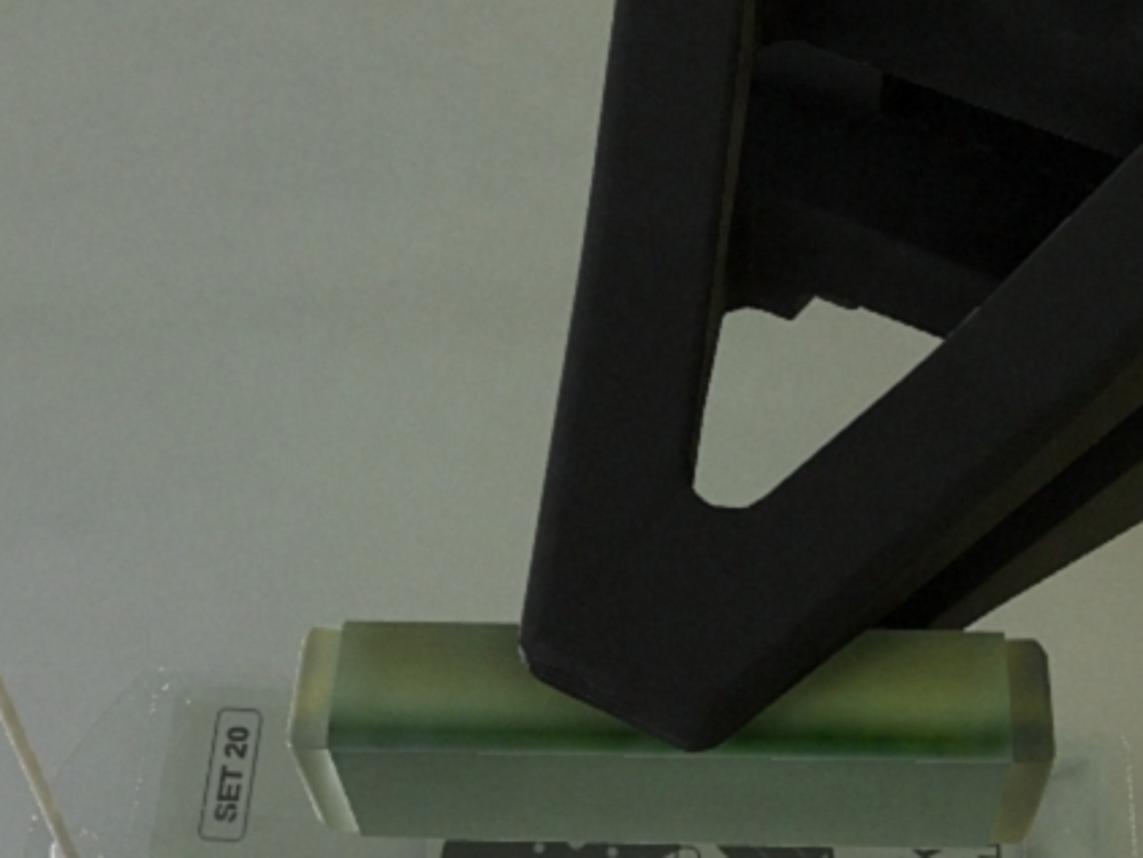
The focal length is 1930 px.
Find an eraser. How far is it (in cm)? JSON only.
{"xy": [362, 761], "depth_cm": 12.7}
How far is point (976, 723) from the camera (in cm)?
12.6
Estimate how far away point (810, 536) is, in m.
0.127
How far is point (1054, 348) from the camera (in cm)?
13.1
